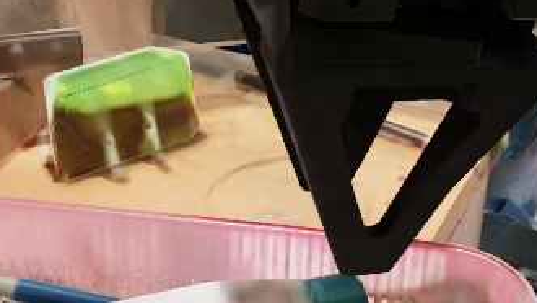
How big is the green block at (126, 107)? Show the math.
True span: about 6.8 cm
Endpoints: (49, 130), (193, 88)
Apparent span = sqrt((193 - 49)^2 + (130 - 88)^2) = 150 px
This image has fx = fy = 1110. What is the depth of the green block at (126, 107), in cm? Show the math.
Distance from the camera = focal length * true span / apparent span = 1110 * 6.8 / 150 = 50.3 cm
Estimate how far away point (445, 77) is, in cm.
25.0
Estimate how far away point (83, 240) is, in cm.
35.9
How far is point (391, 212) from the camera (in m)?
0.292
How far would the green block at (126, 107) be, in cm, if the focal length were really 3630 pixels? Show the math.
Distance from the camera = focal length * true span / apparent span = 3630 * 6.8 / 150 = 164.6 cm
